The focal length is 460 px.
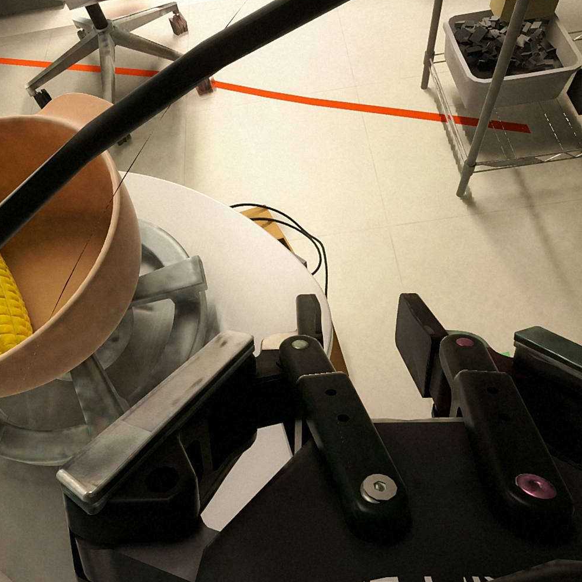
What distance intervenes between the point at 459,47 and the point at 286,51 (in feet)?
2.193

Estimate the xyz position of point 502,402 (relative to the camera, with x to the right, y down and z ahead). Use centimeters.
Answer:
(4.4, 2.3, 9.5)

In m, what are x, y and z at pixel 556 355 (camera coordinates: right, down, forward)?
(0.066, 0.016, 0.114)

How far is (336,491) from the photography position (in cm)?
8.1

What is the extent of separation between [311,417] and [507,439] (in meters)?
0.037

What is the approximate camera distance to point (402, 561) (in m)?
0.068

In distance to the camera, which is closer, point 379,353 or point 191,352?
point 191,352

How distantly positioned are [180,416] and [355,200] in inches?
51.93

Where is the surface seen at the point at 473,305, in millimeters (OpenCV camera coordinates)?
(464, 38, 1165)

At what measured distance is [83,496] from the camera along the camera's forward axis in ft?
0.240

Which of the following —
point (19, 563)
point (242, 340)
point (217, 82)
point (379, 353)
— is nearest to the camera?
point (242, 340)

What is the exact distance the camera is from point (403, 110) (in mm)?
1513

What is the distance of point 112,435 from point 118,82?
6.437 ft

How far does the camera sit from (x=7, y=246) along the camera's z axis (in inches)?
8.70

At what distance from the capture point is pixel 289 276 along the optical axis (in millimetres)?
234

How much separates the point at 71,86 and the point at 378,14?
1219 millimetres

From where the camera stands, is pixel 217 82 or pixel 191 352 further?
pixel 217 82

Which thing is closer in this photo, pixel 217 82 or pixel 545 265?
pixel 545 265

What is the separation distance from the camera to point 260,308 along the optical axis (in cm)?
22.8

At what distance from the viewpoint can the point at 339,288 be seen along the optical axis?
1.230 m

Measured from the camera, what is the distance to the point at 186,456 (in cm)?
8.7

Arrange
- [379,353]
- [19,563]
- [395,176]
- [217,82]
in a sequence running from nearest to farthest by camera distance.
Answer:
[19,563] → [379,353] → [395,176] → [217,82]

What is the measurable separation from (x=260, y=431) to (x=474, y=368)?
0.113 metres
